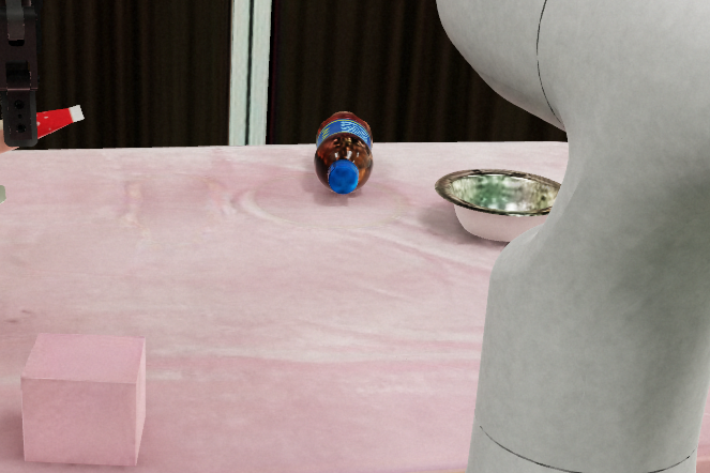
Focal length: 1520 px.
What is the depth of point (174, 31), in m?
1.90
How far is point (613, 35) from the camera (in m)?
0.59
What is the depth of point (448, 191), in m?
1.42
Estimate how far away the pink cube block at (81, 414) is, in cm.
106.0
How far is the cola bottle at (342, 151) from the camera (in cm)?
149.2
